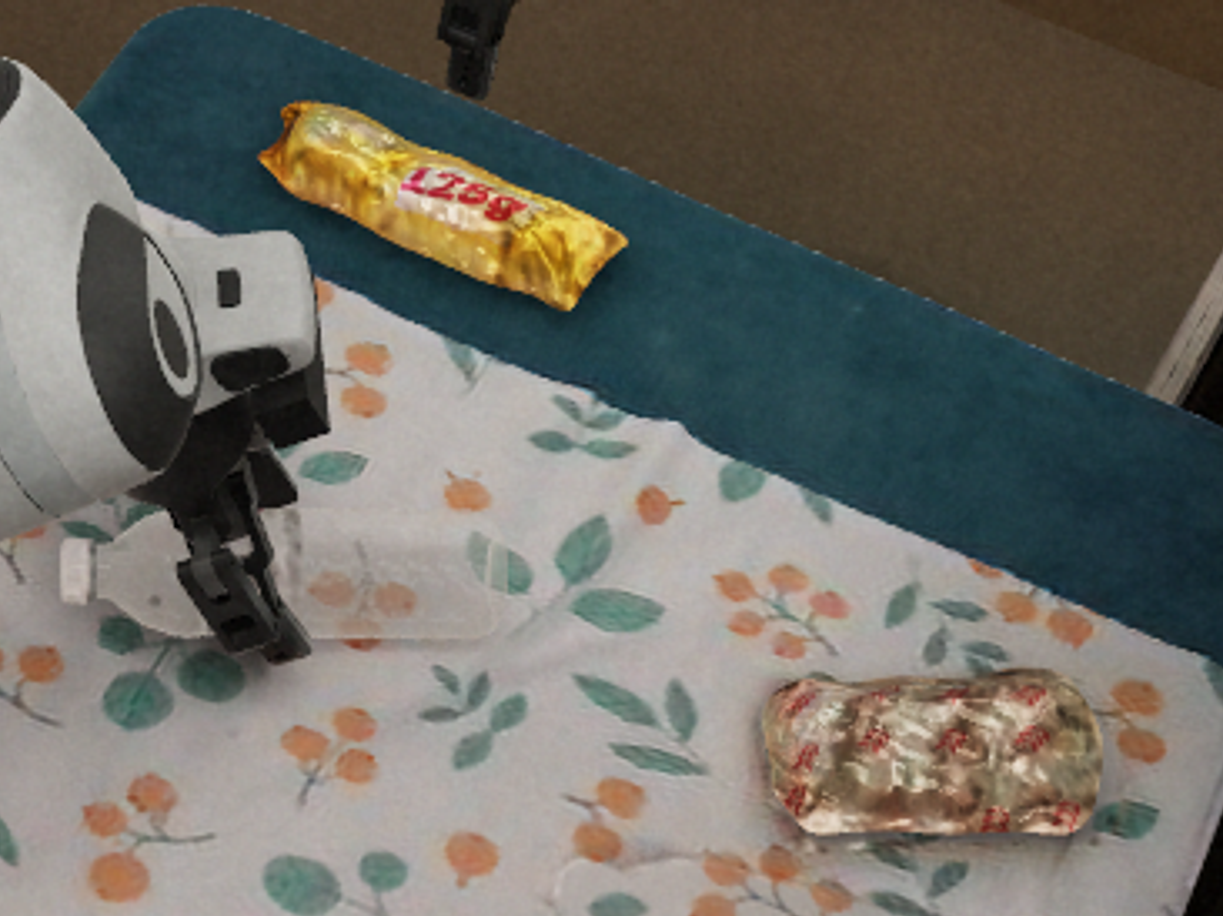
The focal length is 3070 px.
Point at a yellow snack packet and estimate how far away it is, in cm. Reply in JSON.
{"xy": [462, 198], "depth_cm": 162.7}
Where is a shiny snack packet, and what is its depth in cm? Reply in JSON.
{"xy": [987, 777], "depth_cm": 146.1}
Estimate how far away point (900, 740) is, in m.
1.46
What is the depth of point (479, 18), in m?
1.48
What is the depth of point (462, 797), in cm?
144.6
